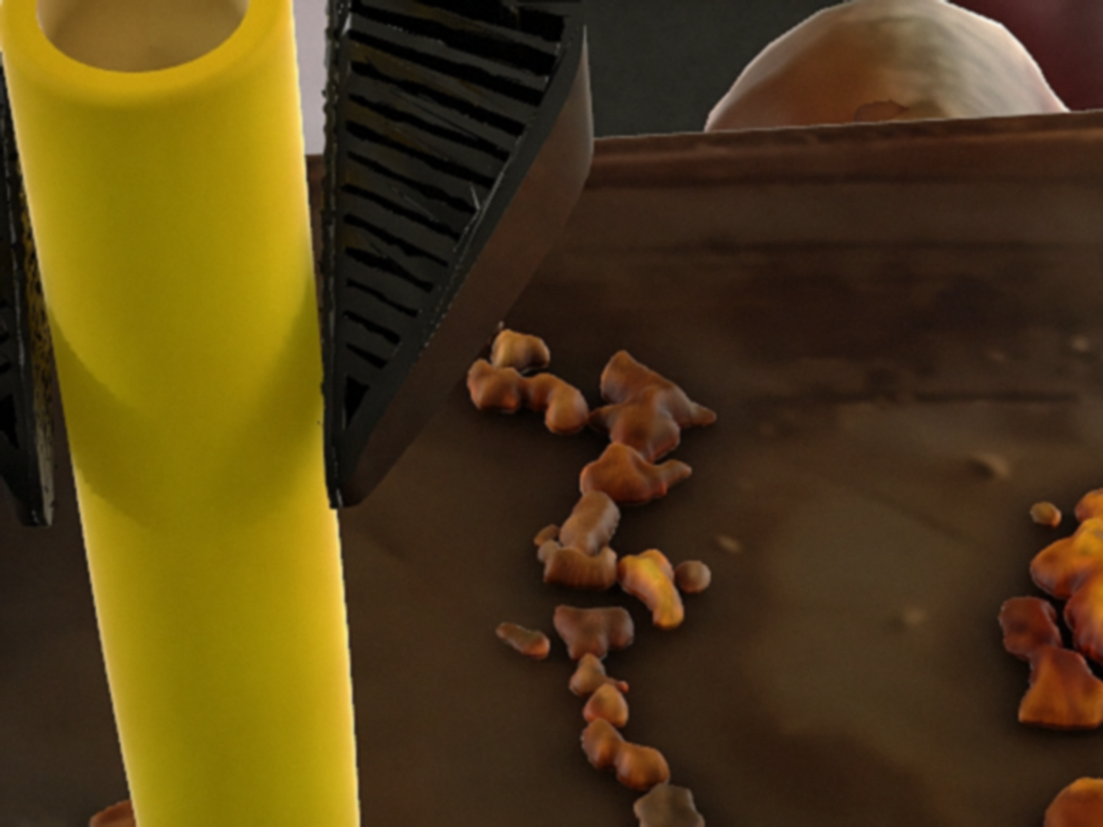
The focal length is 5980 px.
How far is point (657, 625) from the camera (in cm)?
93.8
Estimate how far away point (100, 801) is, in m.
0.899
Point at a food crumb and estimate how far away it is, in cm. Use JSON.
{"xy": [581, 571], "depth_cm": 94.3}
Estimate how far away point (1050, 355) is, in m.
1.002
